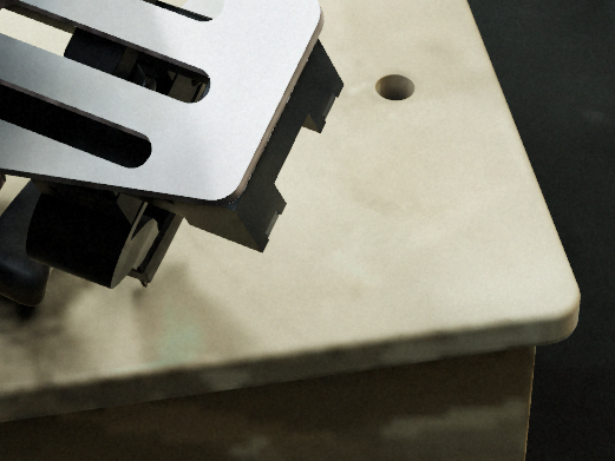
measured depth of the spot at pixel (95, 105) (mm) ... 769
foreground pick, the spot at pixel (561, 126) vs the spot at pixel (486, 281) ... spot at pixel (486, 281)
viewer distance to the spot at pixel (208, 119) (mm) ... 763
the spot at pixel (603, 303) distance to camera (mm) ... 1043
the spot at pixel (400, 242) observed depth (mm) ... 896
lens-to-spot at pixel (4, 35) distance (mm) ... 777
